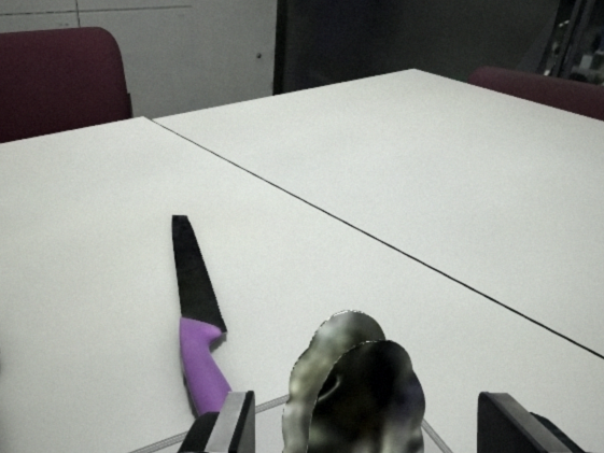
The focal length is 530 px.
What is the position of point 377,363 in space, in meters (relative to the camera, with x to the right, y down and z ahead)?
(0.020, 0.036, 0.138)

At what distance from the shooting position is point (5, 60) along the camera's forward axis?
1.151m

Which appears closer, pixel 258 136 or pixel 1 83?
pixel 258 136

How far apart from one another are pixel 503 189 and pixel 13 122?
1081 mm

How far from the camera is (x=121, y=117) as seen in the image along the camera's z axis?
1369mm

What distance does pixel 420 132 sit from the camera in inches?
35.59

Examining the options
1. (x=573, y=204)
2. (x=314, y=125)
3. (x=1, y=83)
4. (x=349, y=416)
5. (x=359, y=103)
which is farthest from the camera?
(x=1, y=83)

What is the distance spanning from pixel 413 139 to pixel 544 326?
46.7 centimetres

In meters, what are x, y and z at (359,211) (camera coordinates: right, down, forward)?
(0.069, -0.018, 0.633)

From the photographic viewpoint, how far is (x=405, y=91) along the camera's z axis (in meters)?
1.129

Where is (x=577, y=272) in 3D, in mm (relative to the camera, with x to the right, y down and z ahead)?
(292, 49, 553)

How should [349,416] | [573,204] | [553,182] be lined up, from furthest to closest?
[553,182]
[573,204]
[349,416]

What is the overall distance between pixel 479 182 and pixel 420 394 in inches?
25.27

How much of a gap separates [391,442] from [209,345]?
28.0cm

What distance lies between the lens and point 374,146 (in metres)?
0.827

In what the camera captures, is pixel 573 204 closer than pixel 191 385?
No

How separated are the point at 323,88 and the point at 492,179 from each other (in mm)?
466

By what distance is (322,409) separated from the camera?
0.451 ft

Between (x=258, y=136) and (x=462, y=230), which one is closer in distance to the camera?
(x=462, y=230)

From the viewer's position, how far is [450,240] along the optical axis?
59.0cm

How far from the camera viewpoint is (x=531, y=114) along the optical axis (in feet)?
3.478

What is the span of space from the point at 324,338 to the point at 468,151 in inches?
29.59

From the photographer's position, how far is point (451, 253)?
56.6 cm
